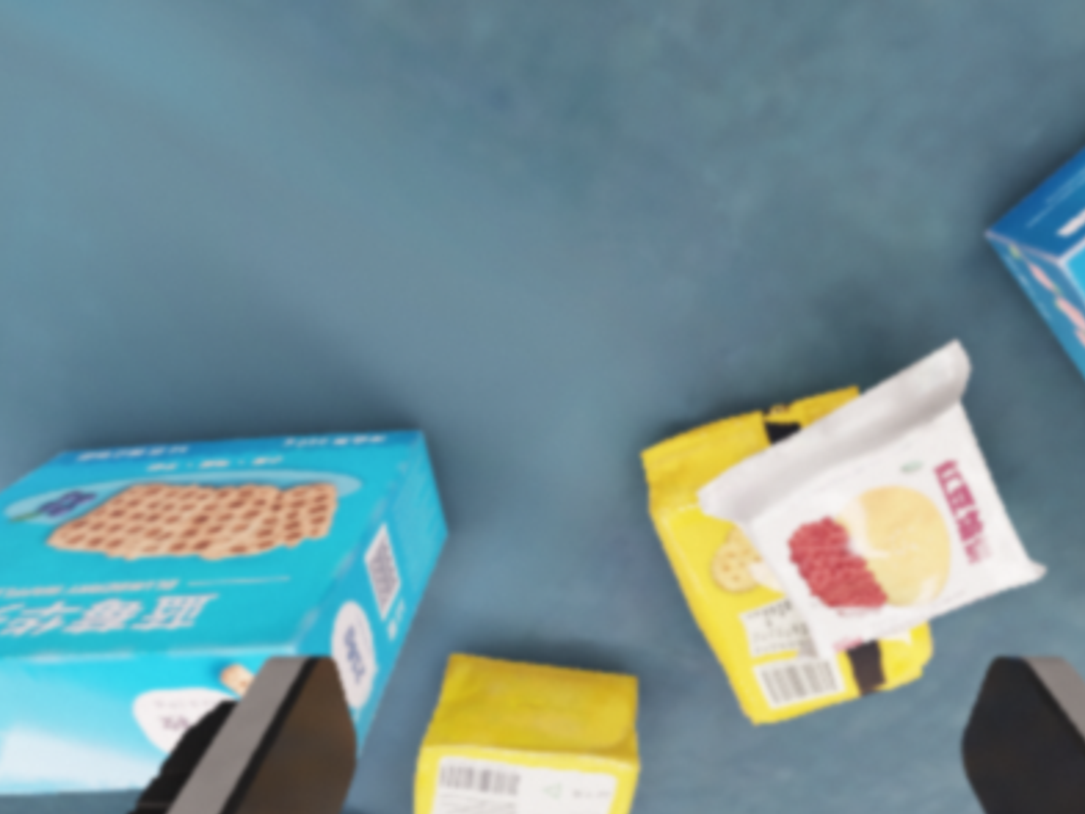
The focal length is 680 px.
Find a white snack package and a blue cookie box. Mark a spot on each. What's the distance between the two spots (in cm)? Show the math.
White snack package: at (926, 522), depth ≈ 23.0 cm
Blue cookie box: at (186, 561), depth ≈ 21.6 cm
Difference in the image plane ≈ 24.2 cm
Depth difference = 23.0 − 21.6 = 1.4 cm
Distance = √(difference in the image plane² + depth difference²) = √(24.2² + 1.4²) = 24.2 cm
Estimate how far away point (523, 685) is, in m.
0.349
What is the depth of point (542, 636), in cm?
35.5
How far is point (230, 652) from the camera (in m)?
0.177
